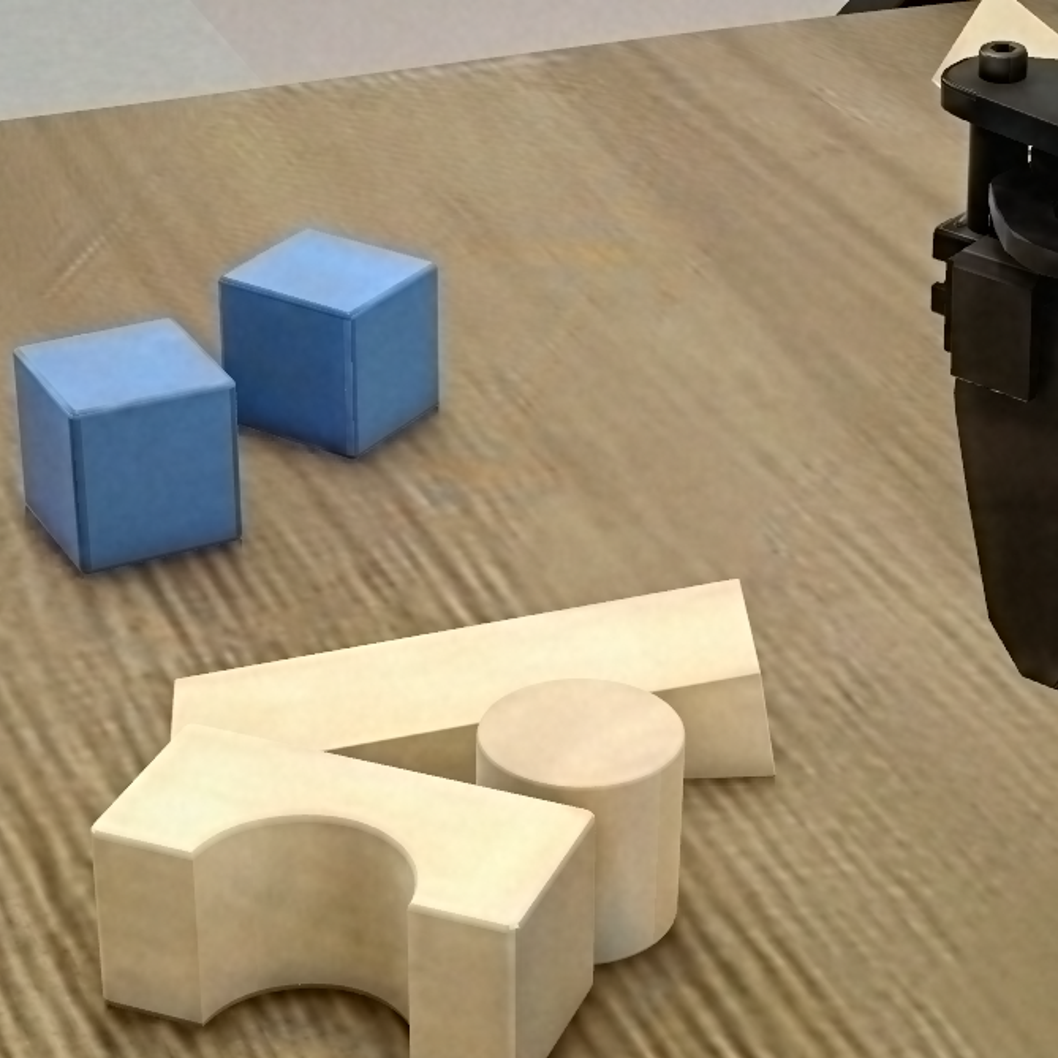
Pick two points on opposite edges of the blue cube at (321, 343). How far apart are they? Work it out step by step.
True size ~ 3.9 cm
Edges: (220, 345), (438, 341)
Apparent size = sqrt((438 - 220)**2 + (345 - 341)**2) = 218 px
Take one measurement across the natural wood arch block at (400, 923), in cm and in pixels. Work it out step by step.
True size ~ 6.8 cm
Edges: (93, 856), (592, 966)
Apparent size = sqrt((592 - 93)**2 + (966 - 856)**2) = 511 px
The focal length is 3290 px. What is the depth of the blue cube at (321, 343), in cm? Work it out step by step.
Depth = focal length * true size / apparent size = 3290 * 3.9 / 218 = 58.9 cm
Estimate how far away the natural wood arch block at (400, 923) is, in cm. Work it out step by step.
Depth = focal length * true size / apparent size = 3290 * 6.8 / 511 = 43.8 cm
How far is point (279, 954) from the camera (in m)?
0.447
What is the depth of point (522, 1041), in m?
0.427
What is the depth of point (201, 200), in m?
0.689
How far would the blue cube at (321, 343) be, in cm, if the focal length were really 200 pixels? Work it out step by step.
Depth = focal length * true size / apparent size = 200 * 3.9 / 218 = 3.6 cm
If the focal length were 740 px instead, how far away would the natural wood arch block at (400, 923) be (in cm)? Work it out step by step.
Depth = focal length * true size / apparent size = 740 * 6.8 / 511 = 9.8 cm
